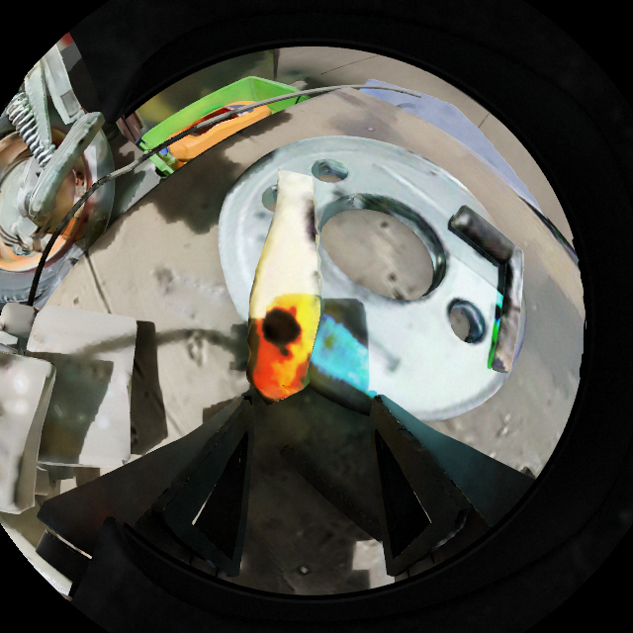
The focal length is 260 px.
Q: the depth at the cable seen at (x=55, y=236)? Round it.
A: Approximately 15cm.
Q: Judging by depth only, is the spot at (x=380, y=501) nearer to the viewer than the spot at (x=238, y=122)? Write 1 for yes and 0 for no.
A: 1
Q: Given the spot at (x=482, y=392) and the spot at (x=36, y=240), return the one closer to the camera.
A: The spot at (x=482, y=392).
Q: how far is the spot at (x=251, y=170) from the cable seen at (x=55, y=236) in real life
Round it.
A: Approximately 22cm.
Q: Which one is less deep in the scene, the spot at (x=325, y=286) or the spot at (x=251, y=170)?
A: The spot at (x=325, y=286).
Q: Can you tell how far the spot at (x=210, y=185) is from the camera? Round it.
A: Approximately 16cm.
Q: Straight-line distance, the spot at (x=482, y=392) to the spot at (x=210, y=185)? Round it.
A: Approximately 21cm.
